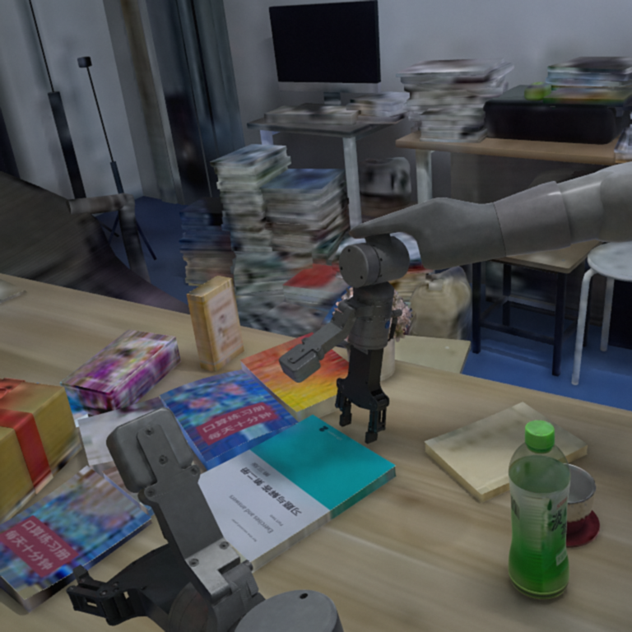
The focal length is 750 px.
Give me the depth of the tan upright block @ column 211, row 326. Measure in feet. Just the number.
Answer: 4.4
Give me the depth of the green drink bottle @ column 532, row 477. Measure in feet. Just the number.
Answer: 2.5
Give me the depth of the round white stool @ column 605, row 262. Measure in feet. Just the number.
Answer: 7.5
Give me the depth of the furniture @ column 566, row 260. Measure in feet. Just the number.
Answer: 7.7
Give me the depth of the small patterned box @ column 139, row 369. Measure in feet. Just the number.
Answer: 4.3
Give me the depth of the blue paperback book @ column 99, row 526. Measure in feet. Just the number.
Answer: 3.3
